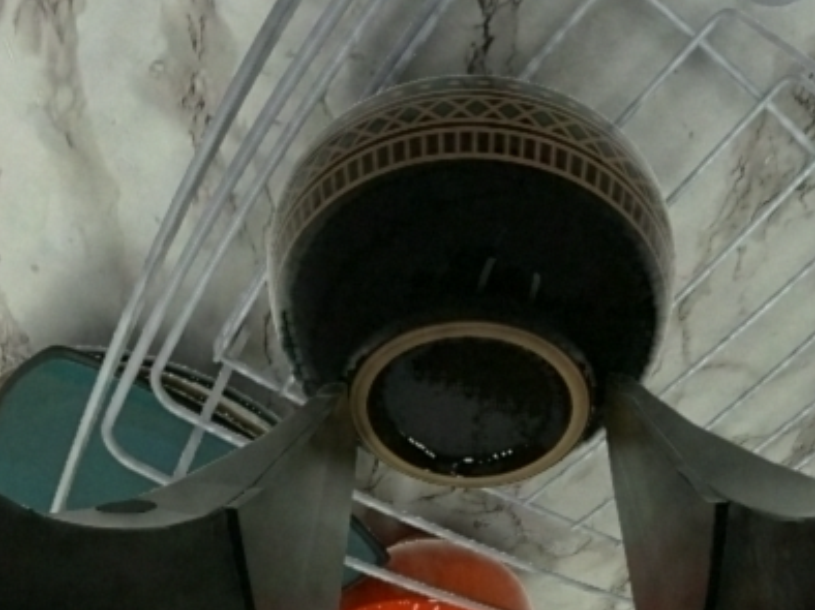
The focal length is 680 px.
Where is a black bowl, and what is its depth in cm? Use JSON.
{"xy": [406, 234], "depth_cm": 13.5}
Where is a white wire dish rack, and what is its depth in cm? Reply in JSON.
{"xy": [350, 38], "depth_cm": 14.6}
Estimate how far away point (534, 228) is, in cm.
13.5
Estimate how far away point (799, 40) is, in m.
0.20
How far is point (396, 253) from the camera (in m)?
0.14
